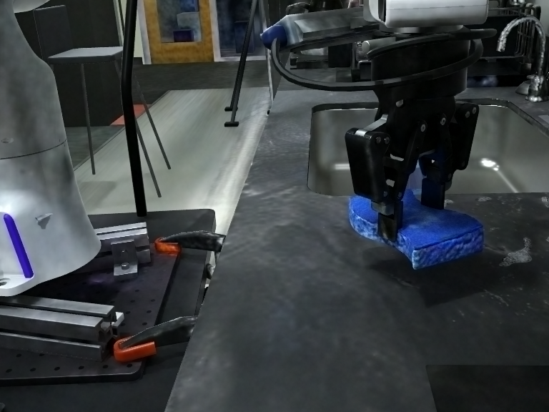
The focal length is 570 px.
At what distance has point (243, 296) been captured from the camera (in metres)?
0.51

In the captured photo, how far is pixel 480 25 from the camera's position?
1231 mm

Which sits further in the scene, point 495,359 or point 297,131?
point 297,131

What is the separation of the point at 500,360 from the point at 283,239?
10.37 inches

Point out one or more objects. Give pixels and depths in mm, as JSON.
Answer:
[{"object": "blue kitchen sponge", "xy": [453, 229], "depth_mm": 472}]

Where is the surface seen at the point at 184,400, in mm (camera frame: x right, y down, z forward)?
(-62, 133, 393)

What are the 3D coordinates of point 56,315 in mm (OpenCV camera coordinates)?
(-233, 116, 611)

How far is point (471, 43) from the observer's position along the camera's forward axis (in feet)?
4.09

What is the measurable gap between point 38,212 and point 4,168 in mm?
58

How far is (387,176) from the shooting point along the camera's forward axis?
1.589 ft

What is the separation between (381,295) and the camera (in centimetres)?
50.4

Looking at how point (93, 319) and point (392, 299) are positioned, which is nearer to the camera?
point (392, 299)

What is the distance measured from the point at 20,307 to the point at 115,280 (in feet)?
0.46

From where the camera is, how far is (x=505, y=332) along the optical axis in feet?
1.46

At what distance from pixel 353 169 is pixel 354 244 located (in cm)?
15.7

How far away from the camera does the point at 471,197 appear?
0.70m

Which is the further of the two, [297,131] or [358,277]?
[297,131]

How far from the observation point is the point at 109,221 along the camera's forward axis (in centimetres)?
98.0
